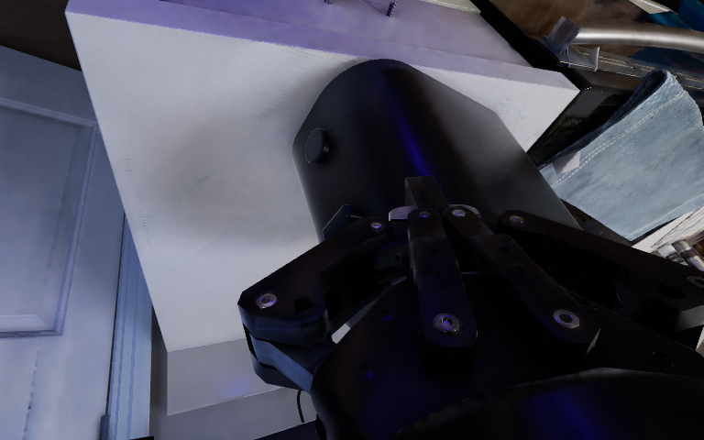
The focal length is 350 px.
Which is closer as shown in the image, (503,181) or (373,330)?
(373,330)

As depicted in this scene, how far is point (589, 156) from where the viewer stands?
0.523 m

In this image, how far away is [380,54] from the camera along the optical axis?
307 millimetres

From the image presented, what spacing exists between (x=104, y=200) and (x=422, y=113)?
2.887 feet

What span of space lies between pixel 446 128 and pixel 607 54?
1.485ft

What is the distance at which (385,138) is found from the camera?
0.244 m

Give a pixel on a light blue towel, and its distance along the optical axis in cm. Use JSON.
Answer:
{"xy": [642, 139], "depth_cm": 52.8}

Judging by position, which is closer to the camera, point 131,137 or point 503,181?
point 503,181

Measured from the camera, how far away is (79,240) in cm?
75.9

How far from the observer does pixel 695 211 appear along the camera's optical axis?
923mm

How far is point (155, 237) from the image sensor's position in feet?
1.317

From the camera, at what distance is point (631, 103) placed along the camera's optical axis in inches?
17.57

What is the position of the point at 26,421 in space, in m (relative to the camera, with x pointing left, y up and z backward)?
(0.516, -0.319, -0.553)

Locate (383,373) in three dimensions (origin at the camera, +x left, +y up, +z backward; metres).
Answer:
(-0.006, -0.032, -0.072)

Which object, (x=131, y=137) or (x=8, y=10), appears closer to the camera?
(x=131, y=137)

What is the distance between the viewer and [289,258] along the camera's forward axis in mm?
526

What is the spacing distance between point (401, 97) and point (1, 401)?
0.757 m

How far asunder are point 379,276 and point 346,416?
63 mm
